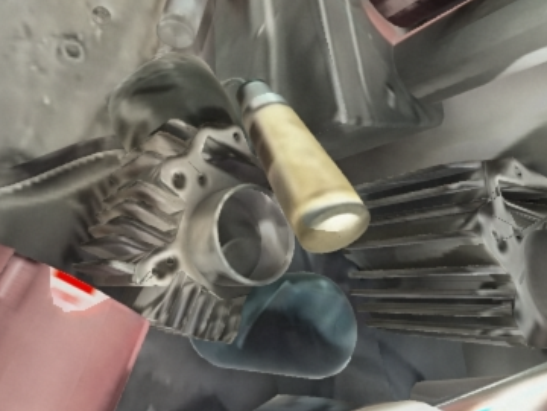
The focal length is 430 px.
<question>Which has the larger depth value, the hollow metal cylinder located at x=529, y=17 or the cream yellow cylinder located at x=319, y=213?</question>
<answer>The hollow metal cylinder sits farther back.</answer>
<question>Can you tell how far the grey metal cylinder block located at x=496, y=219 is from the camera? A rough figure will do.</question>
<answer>Estimated at 0.23 m.</answer>
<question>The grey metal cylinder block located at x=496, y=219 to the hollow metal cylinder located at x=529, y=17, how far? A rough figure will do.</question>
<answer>Close to 0.11 m.</answer>
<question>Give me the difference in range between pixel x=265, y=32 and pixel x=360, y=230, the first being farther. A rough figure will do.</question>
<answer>Pixel x=265, y=32 is farther by 0.08 m.</answer>
